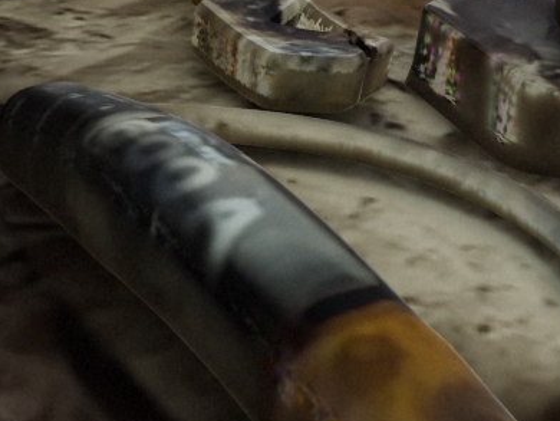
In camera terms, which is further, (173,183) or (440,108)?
(440,108)

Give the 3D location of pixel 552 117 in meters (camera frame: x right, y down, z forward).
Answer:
(0.071, -0.024, 0.345)

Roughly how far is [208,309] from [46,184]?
0.235 feet

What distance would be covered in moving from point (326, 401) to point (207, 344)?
0.125ft

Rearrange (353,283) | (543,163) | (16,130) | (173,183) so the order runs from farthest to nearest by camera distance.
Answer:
(543,163) → (16,130) → (173,183) → (353,283)

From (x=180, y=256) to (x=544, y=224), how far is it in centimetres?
10.6

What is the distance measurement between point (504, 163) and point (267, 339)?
15.0 centimetres

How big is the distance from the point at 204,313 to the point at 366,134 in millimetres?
116

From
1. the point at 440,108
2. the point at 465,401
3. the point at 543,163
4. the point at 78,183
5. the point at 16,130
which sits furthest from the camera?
the point at 440,108

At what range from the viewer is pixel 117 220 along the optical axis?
10.46 inches

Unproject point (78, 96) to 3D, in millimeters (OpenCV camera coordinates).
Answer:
(-47, -27, 304)

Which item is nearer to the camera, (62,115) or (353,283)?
(353,283)

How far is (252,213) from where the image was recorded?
24.7 cm

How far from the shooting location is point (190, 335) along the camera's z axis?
248mm

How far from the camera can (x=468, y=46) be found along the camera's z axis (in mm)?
370

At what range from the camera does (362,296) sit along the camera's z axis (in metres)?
0.23

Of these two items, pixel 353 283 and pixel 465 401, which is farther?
pixel 353 283

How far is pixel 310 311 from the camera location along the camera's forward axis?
225 millimetres

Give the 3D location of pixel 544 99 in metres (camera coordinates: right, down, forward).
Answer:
(0.069, -0.029, 0.344)

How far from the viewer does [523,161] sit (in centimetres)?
35.4

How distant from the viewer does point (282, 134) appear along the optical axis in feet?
1.14

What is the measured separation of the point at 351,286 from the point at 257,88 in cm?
15.2

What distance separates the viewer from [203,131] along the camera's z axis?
279 mm
